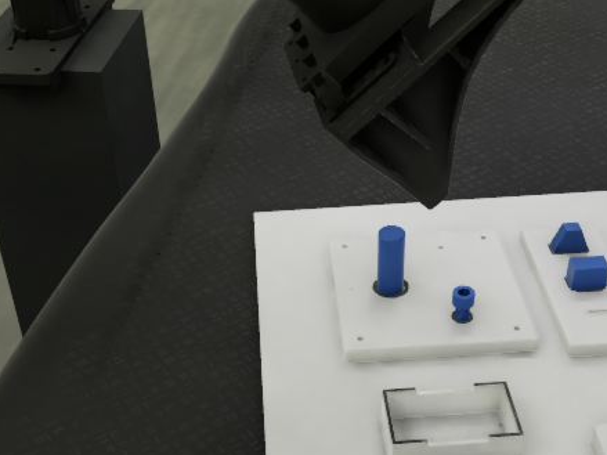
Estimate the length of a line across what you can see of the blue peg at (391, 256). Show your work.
Actual size ≈ 4.4 cm
Endpoints: (391, 225), (391, 295)
Size in pixels = 295 - 225 = 70 px
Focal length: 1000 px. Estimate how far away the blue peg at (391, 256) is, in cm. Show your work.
Distance = focal length × actual size / size in pixels = 1000 × 4.4 / 70 = 62.9 cm
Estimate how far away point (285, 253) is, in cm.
65.4
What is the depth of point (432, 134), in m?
0.47
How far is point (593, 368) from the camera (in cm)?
55.9
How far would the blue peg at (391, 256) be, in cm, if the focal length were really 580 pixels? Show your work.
Distance = focal length × actual size / size in pixels = 580 × 4.4 / 70 = 36.5 cm
